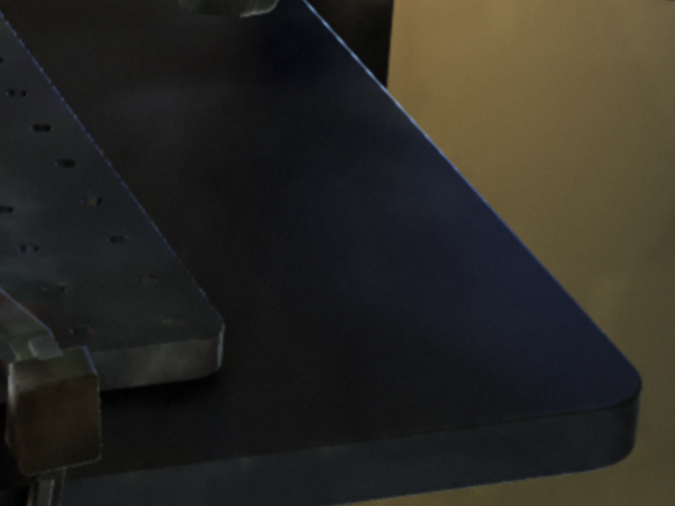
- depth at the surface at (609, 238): 189.3 centimetres
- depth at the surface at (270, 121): 116.4 centimetres
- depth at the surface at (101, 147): 113.9 centimetres
